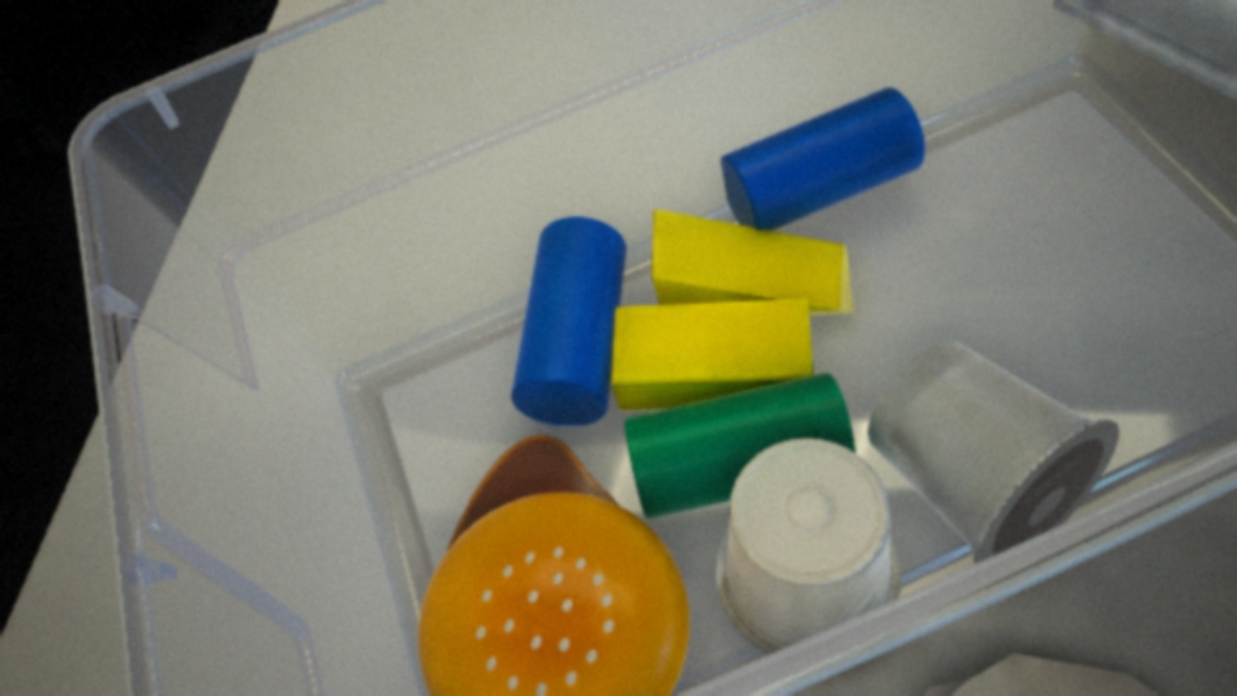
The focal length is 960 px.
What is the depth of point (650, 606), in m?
0.239
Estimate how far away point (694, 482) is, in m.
0.259
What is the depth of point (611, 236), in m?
0.308
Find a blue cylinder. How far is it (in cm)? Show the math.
Pixel: (783, 167)
Opposite edges: (728, 201), (919, 121)
Size in the image = √((919 - 728)² + (201 - 121)²) = 207 px
Actual size ≈ 6.6 cm
Distance from the camera = focal length · actual size / size in the image = 960 · 6.6 / 207 = 30.6 cm
